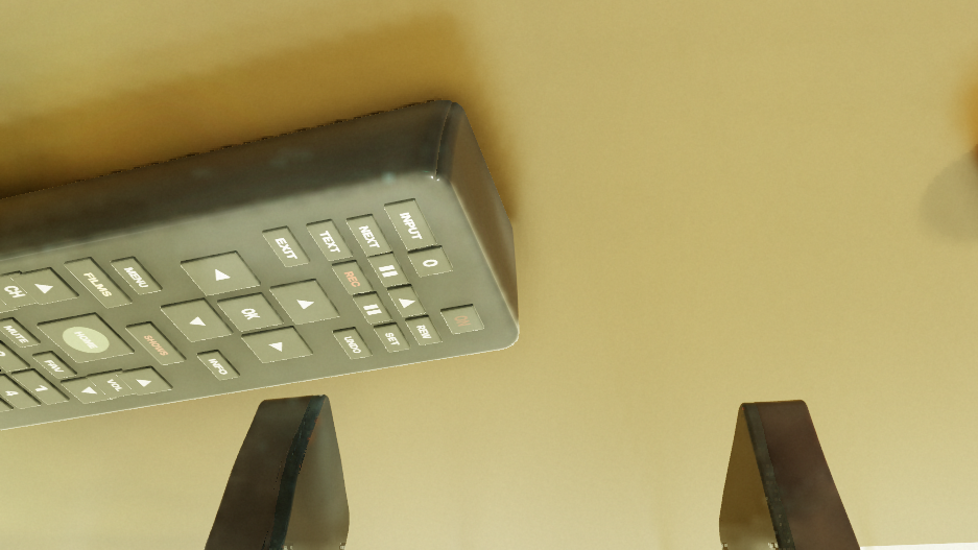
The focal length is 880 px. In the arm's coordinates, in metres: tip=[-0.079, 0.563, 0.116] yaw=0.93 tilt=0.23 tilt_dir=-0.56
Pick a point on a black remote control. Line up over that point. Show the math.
Black remote control: pixel (175, 300)
Going straight down, the gripper lands at: (526, 9)
Gap right in the image ≈ -0.071 m
Gap up in the image ≈ -0.048 m
Image right, in the arm's axes = (cos(yaw), sin(yaw)) = (cos(0.93), sin(0.93)) = (0.598, 0.802)
Image up, in the arm's axes = (-sin(yaw), cos(yaw)) = (-0.802, 0.598)
Move = gap right × image right + gap up × image up = -0.071 × (0.598, 0.802) + (-0.048) × (-0.802, 0.598) = (-0.004, -0.086) m
Target = tip + move = (-0.079, 0.563) + (-0.004, -0.086) = (-0.083, 0.477) m
Distance to move = √((-0.004)² + (-0.086)²) = 0.086 m
Lined up before moving (within 0.02 m)? 0.086 ≥ 0.02, so no
